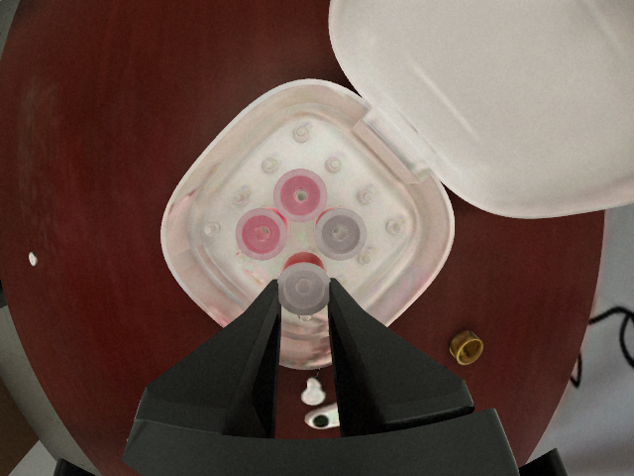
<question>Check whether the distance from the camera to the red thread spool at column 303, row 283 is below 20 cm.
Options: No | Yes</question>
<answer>Yes</answer>
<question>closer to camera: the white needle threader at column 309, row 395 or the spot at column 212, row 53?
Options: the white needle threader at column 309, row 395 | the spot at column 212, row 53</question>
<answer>the spot at column 212, row 53</answer>
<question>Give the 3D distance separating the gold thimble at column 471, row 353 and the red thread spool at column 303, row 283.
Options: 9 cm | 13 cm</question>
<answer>13 cm</answer>
